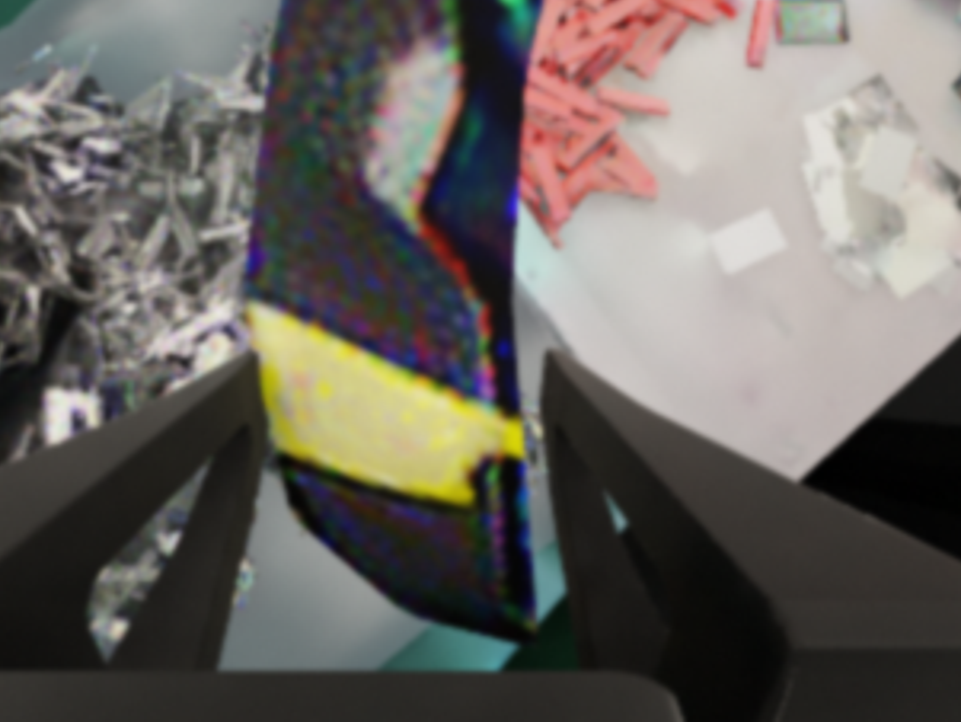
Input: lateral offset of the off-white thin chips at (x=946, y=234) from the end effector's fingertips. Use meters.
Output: Right by 0.209 m
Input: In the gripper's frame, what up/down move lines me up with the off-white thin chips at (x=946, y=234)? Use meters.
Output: Down by 0.033 m
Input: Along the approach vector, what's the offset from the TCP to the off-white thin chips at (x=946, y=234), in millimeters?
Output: About 133 mm
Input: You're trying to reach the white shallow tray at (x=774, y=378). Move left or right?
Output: Right
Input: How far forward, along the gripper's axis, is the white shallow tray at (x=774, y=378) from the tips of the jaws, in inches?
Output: About 3.8 in
